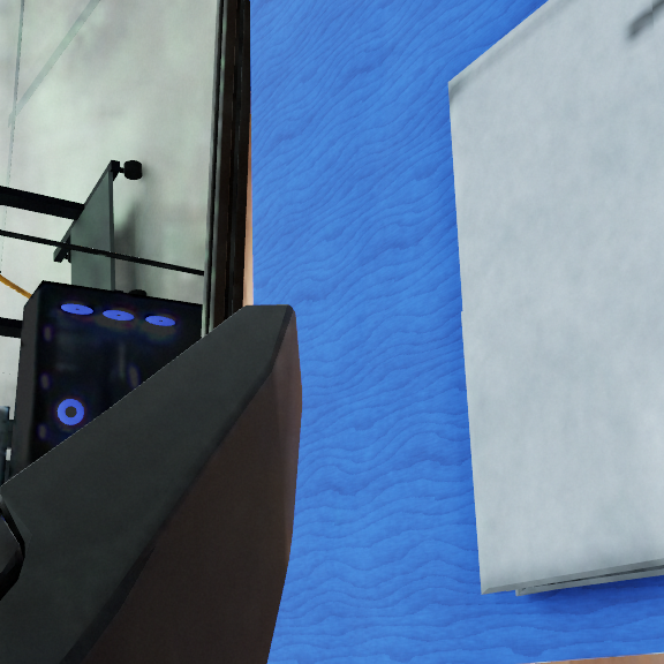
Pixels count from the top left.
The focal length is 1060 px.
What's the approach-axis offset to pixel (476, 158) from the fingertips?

roughly 8.7 inches

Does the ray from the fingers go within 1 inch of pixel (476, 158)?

no

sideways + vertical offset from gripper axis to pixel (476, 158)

right 0.1 inches, down 2.7 inches

